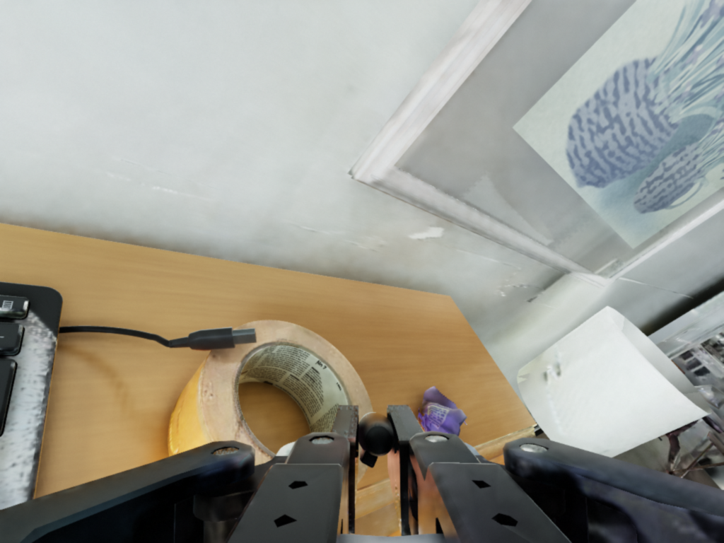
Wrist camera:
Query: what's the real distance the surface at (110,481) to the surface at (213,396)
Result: Straight line: 0.141 m.
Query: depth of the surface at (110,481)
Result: Its depth is about 0.060 m.
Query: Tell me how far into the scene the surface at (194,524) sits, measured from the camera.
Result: Roughly 0.073 m.
